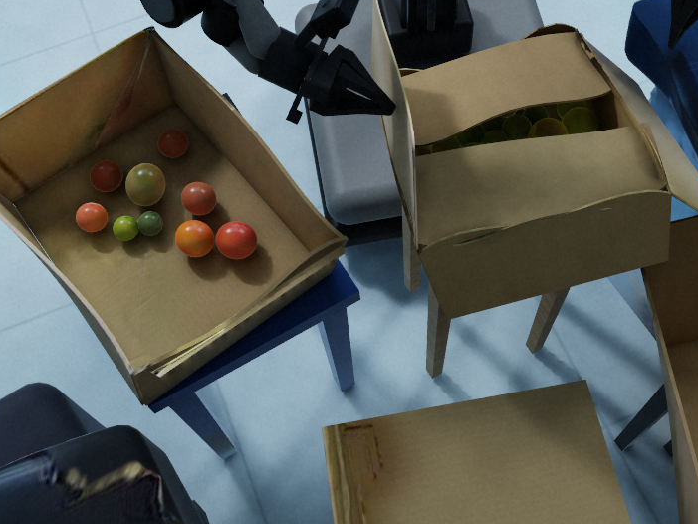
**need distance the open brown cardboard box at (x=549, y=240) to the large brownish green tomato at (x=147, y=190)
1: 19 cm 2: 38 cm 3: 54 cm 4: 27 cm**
3

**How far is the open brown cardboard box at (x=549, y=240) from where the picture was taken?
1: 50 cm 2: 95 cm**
2

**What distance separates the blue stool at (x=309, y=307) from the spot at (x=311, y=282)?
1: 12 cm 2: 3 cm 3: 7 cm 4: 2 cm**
2

